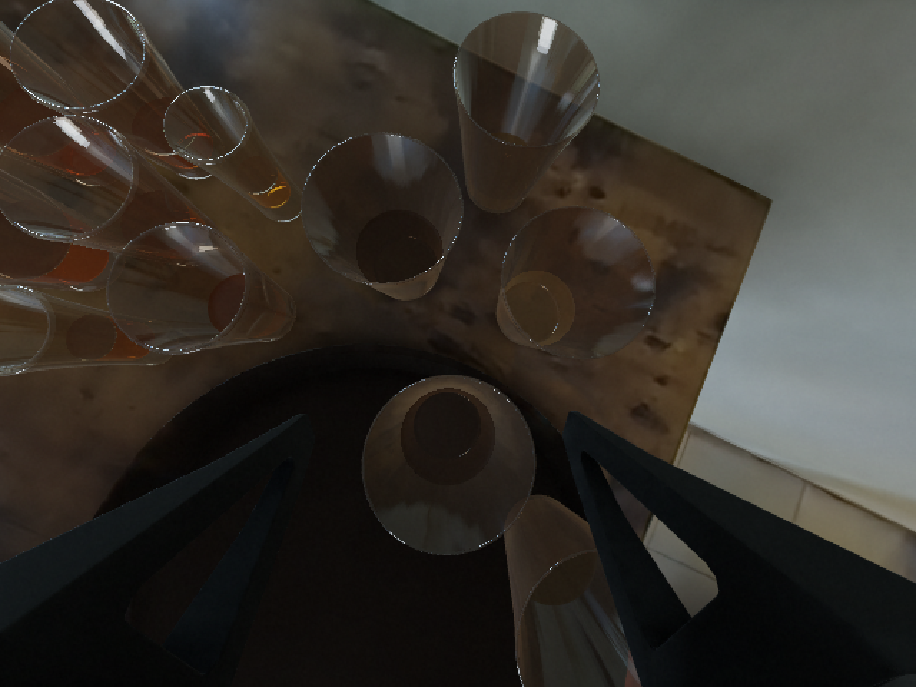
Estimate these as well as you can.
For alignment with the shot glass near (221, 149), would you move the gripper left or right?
Left.
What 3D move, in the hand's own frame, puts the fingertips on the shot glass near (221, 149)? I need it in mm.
Left 136 mm, up 103 mm, forward 136 mm.
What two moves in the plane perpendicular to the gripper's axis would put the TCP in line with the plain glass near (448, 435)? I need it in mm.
Right 2 mm, down 53 mm.
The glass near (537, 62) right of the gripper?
Yes.
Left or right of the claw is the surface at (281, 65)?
Left.
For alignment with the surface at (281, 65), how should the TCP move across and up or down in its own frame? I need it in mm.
Left 129 mm, up 170 mm.
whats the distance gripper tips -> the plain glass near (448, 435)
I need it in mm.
68 mm.
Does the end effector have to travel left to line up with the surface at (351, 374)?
Yes.
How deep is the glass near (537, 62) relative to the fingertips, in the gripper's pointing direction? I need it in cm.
14.3 cm.
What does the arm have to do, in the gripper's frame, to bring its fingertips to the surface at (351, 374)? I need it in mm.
Left 69 mm, down 39 mm, forward 92 mm.
